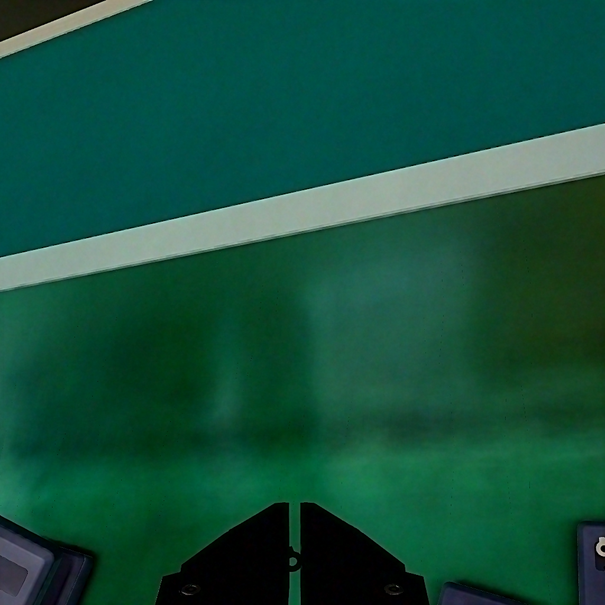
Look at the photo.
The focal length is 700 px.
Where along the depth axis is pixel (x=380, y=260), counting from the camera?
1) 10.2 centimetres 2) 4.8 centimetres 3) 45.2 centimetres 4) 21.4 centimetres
3

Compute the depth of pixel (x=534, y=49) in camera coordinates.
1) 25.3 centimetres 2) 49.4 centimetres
2

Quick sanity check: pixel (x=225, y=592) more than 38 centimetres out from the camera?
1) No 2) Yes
1

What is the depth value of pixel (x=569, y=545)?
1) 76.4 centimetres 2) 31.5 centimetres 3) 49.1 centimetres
2

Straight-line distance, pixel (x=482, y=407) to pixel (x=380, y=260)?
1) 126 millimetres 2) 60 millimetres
1

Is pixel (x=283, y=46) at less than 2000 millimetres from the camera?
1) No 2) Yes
2

